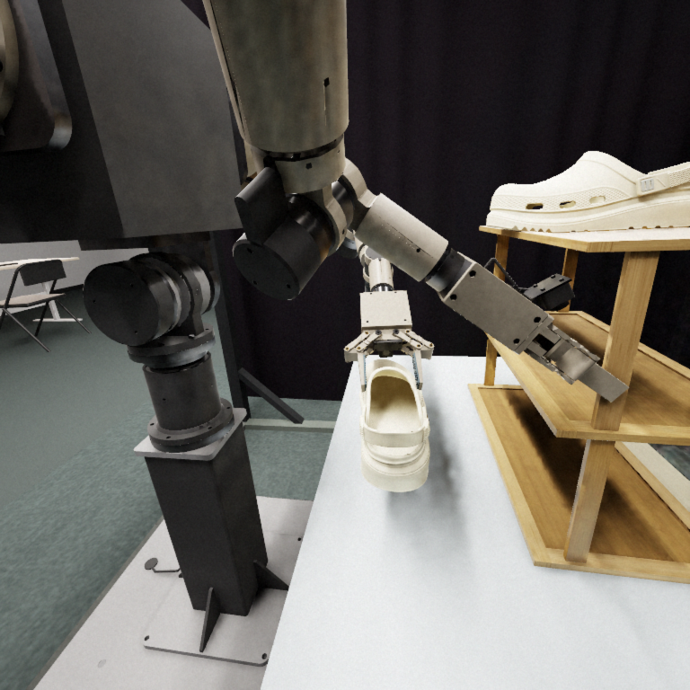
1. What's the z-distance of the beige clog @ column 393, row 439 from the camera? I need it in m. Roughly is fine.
0.4 metres.
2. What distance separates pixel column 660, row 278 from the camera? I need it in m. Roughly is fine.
1.5 metres.
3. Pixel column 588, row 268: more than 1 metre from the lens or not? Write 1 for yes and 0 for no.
1
